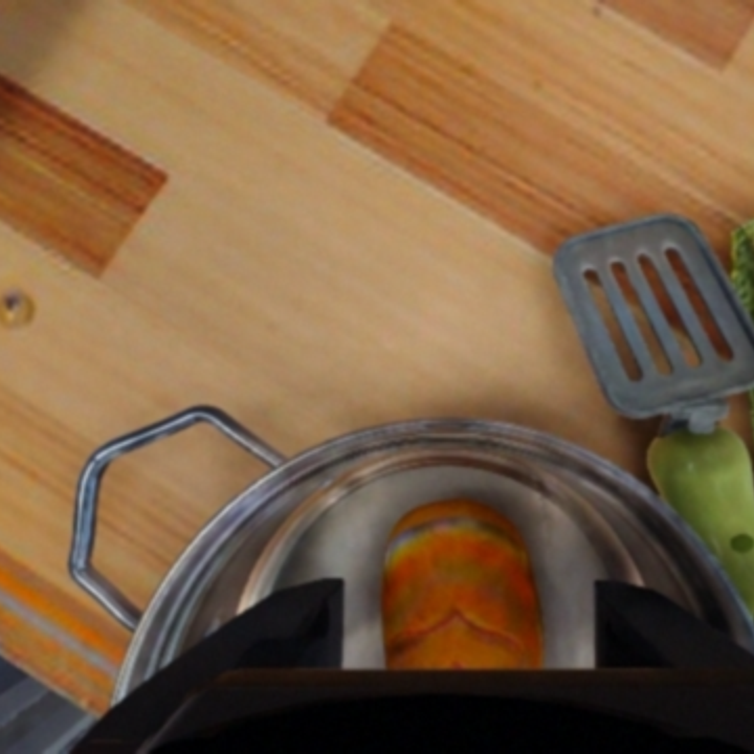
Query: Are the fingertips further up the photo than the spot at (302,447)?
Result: no
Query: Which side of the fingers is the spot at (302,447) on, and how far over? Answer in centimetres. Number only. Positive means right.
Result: -3.5
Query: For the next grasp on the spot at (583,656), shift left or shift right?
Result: right
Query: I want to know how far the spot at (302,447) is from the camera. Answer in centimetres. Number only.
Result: 9.8
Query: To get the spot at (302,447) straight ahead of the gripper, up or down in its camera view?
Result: up
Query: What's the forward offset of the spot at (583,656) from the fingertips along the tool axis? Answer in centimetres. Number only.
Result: 1.9
